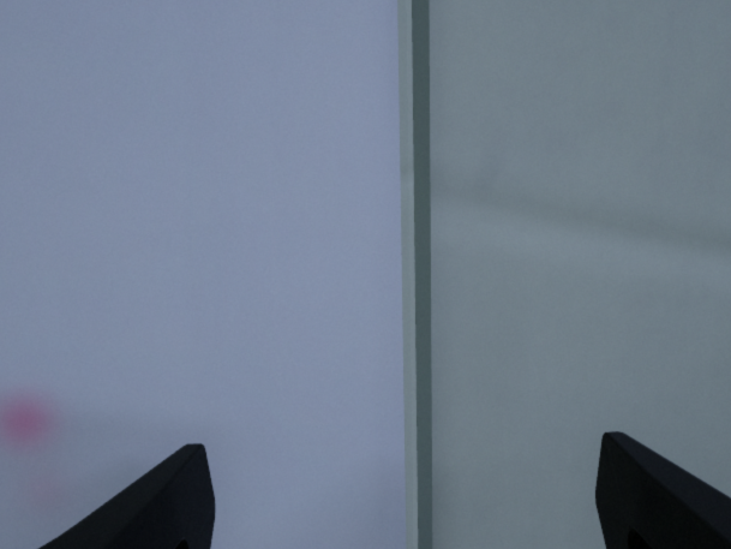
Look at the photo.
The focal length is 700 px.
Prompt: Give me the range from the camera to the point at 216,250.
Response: approximately 14.8 centimeters

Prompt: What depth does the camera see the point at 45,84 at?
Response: approximately 13.4 centimeters

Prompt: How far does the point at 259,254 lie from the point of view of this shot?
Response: approximately 15.1 centimeters

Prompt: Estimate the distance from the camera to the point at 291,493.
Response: approximately 16.5 centimeters

